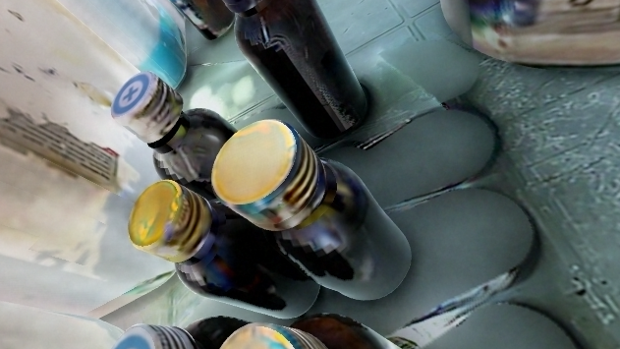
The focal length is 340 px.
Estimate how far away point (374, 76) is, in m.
0.235
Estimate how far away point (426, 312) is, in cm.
15.3
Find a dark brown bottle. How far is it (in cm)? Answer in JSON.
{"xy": [297, 21], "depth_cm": 16.1}
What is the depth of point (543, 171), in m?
0.155
